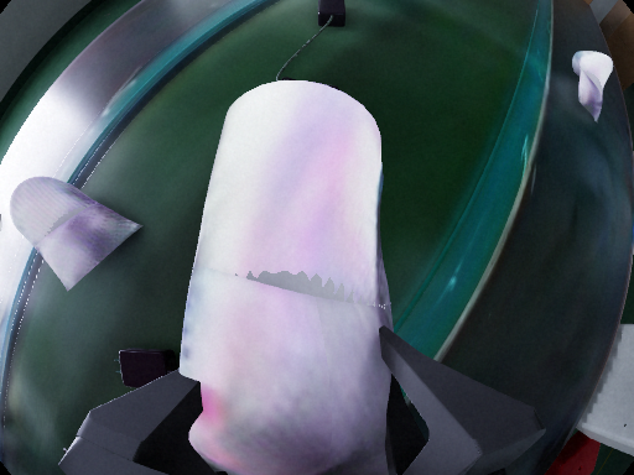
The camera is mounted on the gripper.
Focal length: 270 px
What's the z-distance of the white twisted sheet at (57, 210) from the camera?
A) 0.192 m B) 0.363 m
A

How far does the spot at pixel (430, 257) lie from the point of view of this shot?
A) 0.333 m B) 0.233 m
B

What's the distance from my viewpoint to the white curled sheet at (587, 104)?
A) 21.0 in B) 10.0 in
B

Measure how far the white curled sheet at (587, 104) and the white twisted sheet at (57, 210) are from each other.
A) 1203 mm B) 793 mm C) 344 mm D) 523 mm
B

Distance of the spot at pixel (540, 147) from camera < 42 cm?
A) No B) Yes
B

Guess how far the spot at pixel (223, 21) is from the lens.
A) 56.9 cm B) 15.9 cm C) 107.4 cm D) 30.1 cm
D

